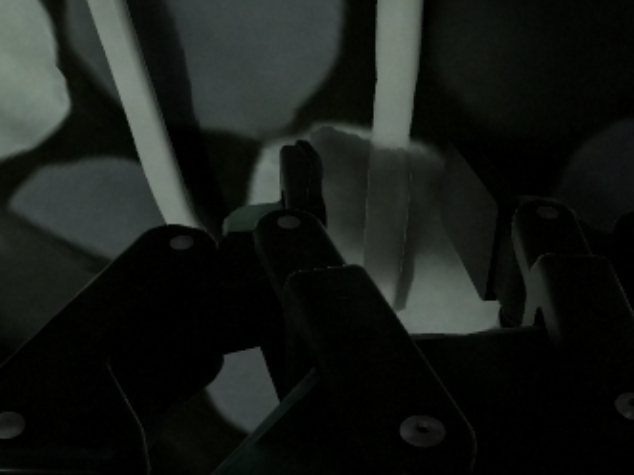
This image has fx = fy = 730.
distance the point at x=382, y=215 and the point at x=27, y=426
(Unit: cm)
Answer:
11.8
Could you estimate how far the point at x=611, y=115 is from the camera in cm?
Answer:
15.9
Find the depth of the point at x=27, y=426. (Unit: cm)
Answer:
7.8
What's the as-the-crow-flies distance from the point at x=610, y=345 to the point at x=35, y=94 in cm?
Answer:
19.8
